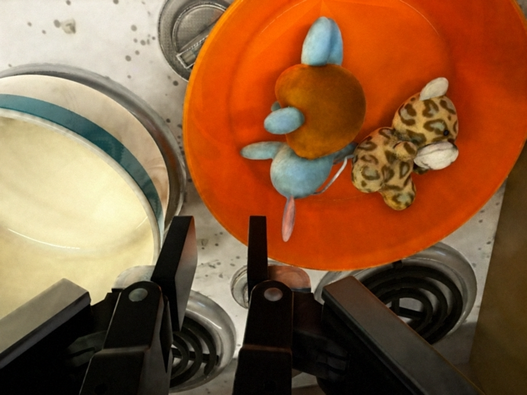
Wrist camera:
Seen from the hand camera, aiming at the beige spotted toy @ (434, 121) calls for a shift up.
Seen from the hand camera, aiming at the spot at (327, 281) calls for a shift down.
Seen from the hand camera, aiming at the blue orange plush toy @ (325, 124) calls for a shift up.
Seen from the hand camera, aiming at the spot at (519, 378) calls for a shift down.
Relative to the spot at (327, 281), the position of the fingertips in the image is higher.
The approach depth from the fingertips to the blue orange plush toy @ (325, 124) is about 1.8 inches.
